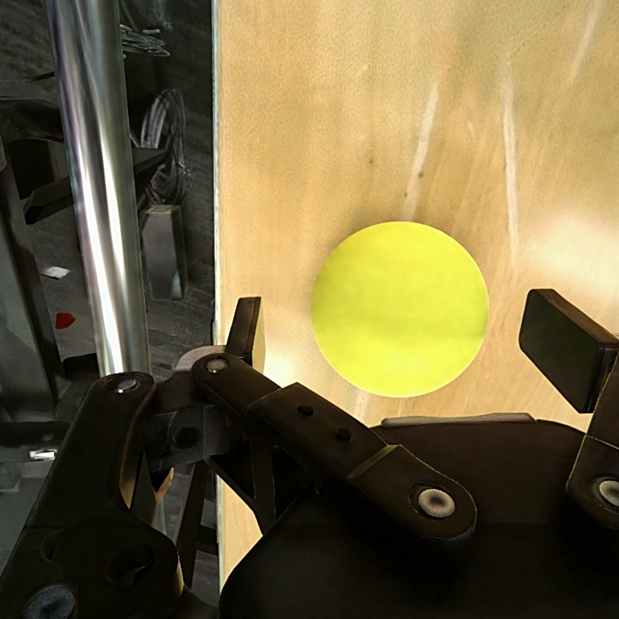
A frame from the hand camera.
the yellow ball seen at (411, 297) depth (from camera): 13 cm
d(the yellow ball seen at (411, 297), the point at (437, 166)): 6 cm
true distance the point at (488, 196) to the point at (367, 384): 9 cm
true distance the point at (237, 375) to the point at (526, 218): 13 cm
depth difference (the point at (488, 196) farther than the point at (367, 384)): 3 cm
